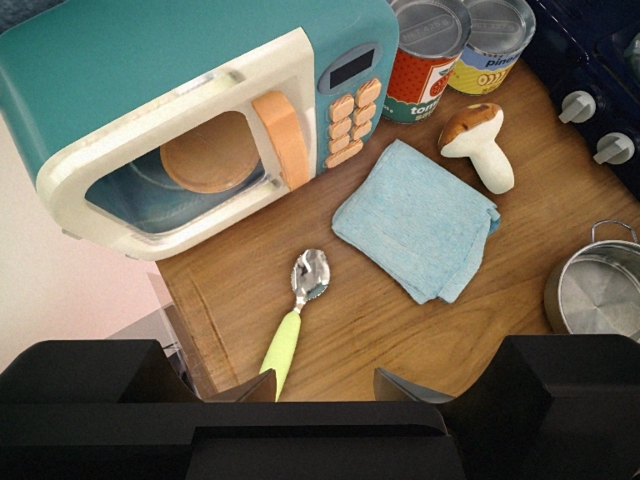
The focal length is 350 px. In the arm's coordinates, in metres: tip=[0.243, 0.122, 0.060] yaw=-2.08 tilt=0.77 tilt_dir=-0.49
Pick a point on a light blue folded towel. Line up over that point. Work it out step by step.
Light blue folded towel: pixel (433, 204)
Spot straight below the gripper: (327, 353)
Error right in the picture ≈ 0.097 m
Error up in the picture ≈ 0.126 m
Picture right, in the arm's axes = (cos(yaw), sin(yaw)) = (cos(-2.08), sin(-2.08)) = (-0.487, -0.873)
Picture up, in the arm's axes = (-sin(yaw), cos(yaw)) = (0.873, -0.487)
Move = error right * picture right + error up * picture up = 0.097 * (-0.487, -0.873) + 0.126 * (0.873, -0.487) = (0.063, -0.146) m
New position = tip + move = (0.243, 0.122) + (0.063, -0.146) = (0.306, -0.024) m
Length of the move = sqrt(0.063^2 + (-0.146)^2) = 0.159 m
Already lined up (within 0.02 m)? 0.159 >= 0.02, so no
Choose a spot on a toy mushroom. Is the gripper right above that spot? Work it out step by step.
Toy mushroom: pixel (470, 137)
Spot straight below the gripper: (327, 353)
Error right in the picture ≈ 0.122 m
Error up in the picture ≈ 0.175 m
Picture right, in the arm's axes = (cos(yaw), sin(yaw)) = (cos(-2.08), sin(-2.08)) = (-0.487, -0.873)
Picture up, in the arm's axes = (-sin(yaw), cos(yaw)) = (0.873, -0.487)
Move = error right * picture right + error up * picture up = 0.122 * (-0.487, -0.873) + 0.175 * (0.873, -0.487) = (0.093, -0.192) m
New position = tip + move = (0.243, 0.122) + (0.093, -0.192) = (0.336, -0.070) m
Length of the move = sqrt(0.093^2 + (-0.192)^2) = 0.213 m
Lined up (within 0.02 m)? 0.213 >= 0.02, so no
